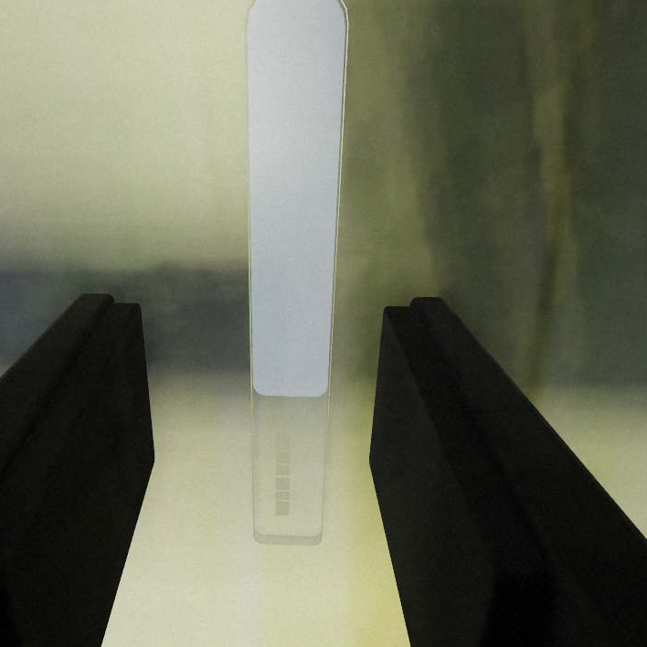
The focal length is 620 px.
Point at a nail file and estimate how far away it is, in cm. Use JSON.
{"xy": [291, 37], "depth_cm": 7.5}
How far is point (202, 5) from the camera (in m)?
0.077
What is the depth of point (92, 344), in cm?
6.0
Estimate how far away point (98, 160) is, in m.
0.086
